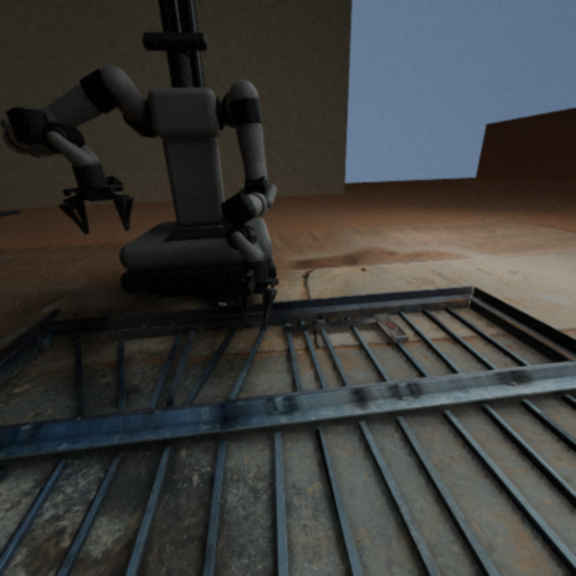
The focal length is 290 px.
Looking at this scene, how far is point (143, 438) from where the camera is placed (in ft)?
1.463

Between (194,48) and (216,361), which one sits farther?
(194,48)

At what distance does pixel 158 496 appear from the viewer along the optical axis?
38.5cm

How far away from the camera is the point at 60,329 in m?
0.763

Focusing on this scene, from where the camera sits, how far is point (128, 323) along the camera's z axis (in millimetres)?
781

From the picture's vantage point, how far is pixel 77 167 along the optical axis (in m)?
0.613

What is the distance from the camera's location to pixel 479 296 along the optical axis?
2.810ft

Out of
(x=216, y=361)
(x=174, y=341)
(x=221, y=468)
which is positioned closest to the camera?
(x=221, y=468)

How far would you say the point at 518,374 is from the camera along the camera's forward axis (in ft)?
1.731

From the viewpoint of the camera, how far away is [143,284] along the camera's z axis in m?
0.910

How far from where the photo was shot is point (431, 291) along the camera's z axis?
0.864m

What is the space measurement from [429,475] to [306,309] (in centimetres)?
48.9

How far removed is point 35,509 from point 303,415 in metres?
0.369

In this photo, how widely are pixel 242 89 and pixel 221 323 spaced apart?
2.117 feet

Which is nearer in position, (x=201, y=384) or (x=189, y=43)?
(x=201, y=384)

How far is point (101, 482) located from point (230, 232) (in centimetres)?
47.6

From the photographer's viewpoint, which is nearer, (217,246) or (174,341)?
(174,341)

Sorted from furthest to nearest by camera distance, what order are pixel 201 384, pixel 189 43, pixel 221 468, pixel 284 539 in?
pixel 189 43 > pixel 201 384 > pixel 221 468 > pixel 284 539

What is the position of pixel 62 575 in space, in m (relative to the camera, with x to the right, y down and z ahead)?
(-0.239, 0.305, 0.311)

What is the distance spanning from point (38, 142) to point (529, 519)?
101.0cm

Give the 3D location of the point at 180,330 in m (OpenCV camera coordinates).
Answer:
(-0.284, 0.111, 0.775)

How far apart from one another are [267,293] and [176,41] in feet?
2.597

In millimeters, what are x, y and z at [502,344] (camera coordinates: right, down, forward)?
(491, 130, 672)
